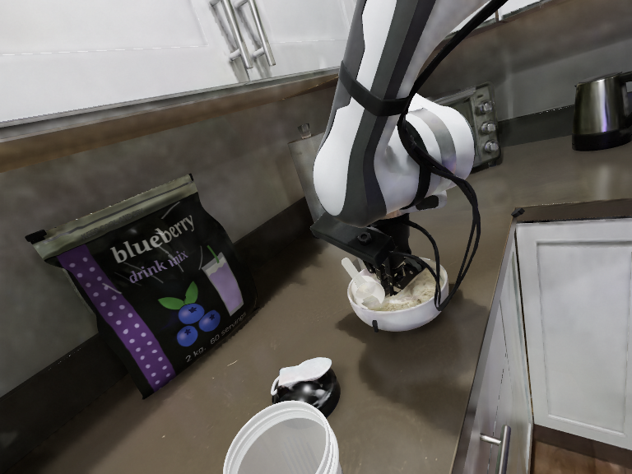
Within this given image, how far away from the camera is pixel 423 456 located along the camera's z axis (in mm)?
341

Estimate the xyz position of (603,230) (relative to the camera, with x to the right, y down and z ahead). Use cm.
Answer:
(64.9, -1.6, 72.3)

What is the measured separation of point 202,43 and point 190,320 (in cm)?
46.2

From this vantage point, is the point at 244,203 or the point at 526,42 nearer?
the point at 244,203

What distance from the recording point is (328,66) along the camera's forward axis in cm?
72.0

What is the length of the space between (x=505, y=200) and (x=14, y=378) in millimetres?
1105

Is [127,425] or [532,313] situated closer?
[127,425]

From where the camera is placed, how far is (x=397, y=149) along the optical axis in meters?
0.302

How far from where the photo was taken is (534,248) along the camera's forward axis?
0.821 meters

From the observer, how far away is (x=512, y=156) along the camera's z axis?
1154mm

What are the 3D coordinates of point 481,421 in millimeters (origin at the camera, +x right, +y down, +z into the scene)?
(242, 270, 469)

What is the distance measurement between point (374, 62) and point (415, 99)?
5.82 inches

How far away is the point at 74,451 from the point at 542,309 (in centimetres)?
108.9

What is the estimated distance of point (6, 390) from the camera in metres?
0.534

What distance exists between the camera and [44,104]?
32.2 cm

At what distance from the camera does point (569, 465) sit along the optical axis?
105.9cm

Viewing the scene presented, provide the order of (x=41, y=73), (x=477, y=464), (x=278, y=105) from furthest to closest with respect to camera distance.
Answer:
(x=278, y=105), (x=477, y=464), (x=41, y=73)

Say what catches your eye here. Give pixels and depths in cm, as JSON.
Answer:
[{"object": "white bowl", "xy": [419, 311], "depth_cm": 45.9}, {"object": "white plastic scoop", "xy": [367, 284], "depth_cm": 55.1}, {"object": "steel electric kettle", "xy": [587, 139], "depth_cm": 96.1}]
